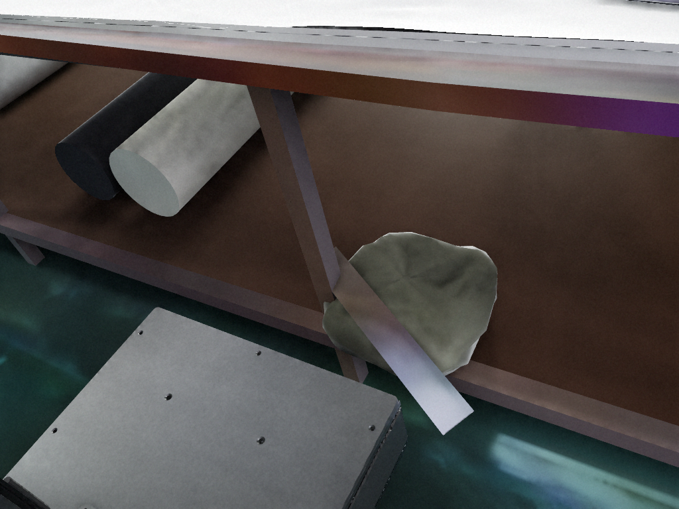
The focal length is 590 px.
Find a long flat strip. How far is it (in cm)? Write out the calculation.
Pixel: (401, 362)
Endpoints: (378, 351), (405, 328)
Size in pixels = sqrt((405 - 378)^2 + (351 - 328)^2) = 35 px
True size ≈ 6.1 cm
Depth = focal length * true size / size in pixels = 590 * 6.1 / 35 = 102.8 cm
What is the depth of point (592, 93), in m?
0.508
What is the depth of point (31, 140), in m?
2.050
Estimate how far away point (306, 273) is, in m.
1.338
